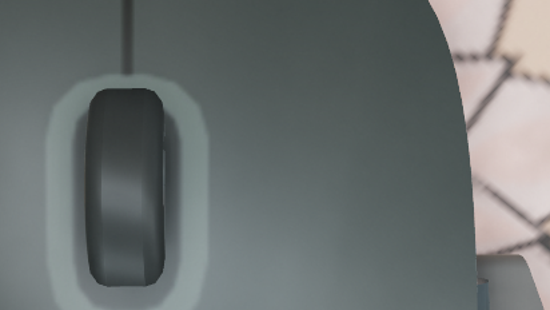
extra camera distance the surface at x=530, y=225 compared to the surface at x=407, y=94 - 42 millimeters
real distance the surface at x=530, y=225 to the surface at x=407, y=94 - 49 millimeters
the surface at x=183, y=158 vs the surface at x=529, y=35 farther - The surface at x=529, y=35
